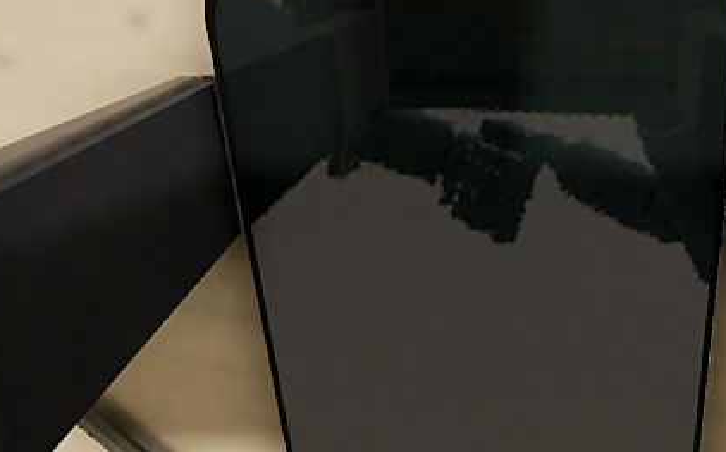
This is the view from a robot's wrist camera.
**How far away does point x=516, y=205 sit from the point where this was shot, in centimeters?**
8.9

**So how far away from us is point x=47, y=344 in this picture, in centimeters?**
6.9

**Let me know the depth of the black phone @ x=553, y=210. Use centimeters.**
8.8

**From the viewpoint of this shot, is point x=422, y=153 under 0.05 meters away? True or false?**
false

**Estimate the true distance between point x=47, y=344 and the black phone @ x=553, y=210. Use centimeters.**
6.7

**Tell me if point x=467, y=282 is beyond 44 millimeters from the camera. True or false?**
true

